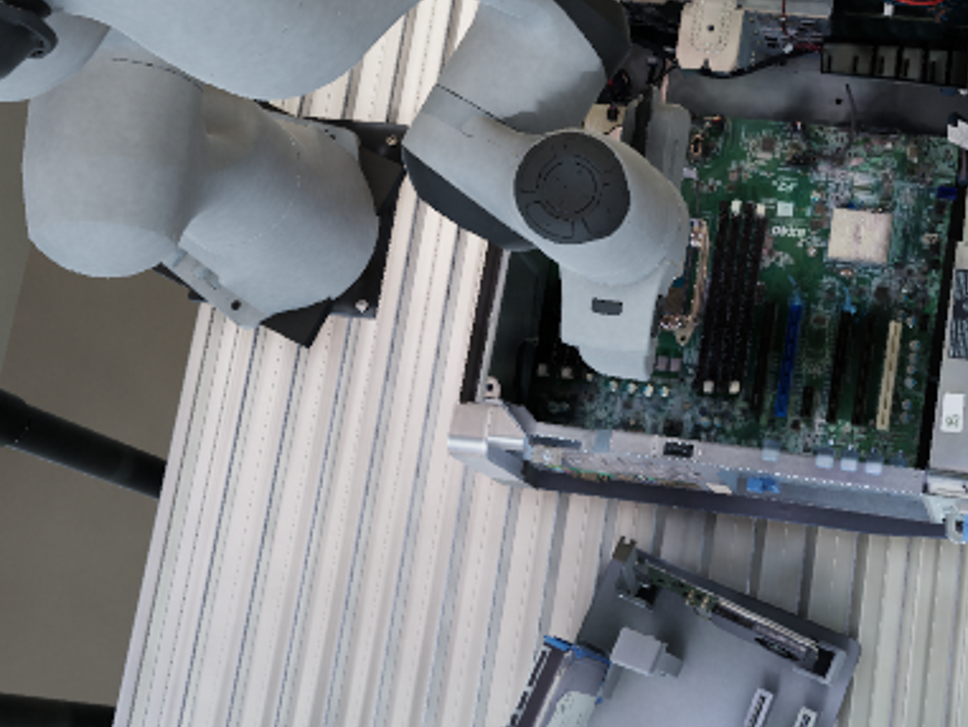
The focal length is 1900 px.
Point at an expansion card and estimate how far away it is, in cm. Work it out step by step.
Location: (740, 629)
Opposite edges: (612, 555), (812, 668)
Size in the image = sqrt((812 - 612)^2 + (668 - 555)^2) = 230 px
Physical size: about 17.6 cm
Distance = focal length * physical size / size in the image = 1900 * 17.6 / 230 = 145.4 cm
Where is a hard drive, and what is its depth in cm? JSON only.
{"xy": [570, 700], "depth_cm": 136.5}
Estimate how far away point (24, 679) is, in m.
2.238
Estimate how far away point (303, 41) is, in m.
1.010
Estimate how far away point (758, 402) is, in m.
1.476
